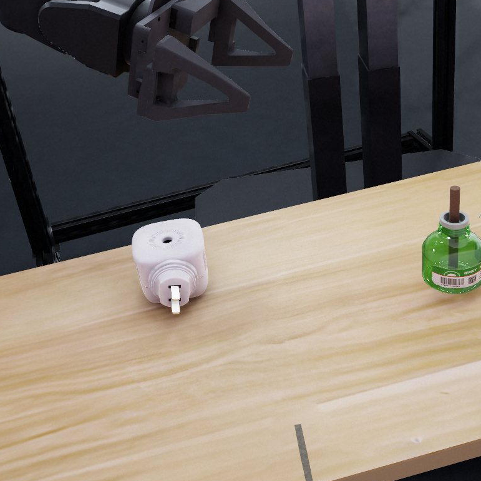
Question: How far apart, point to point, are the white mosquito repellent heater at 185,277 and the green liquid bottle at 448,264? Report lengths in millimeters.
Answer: about 199 mm

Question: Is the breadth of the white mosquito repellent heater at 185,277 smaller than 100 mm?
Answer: yes

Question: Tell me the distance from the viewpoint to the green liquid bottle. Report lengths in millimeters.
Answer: about 553 mm

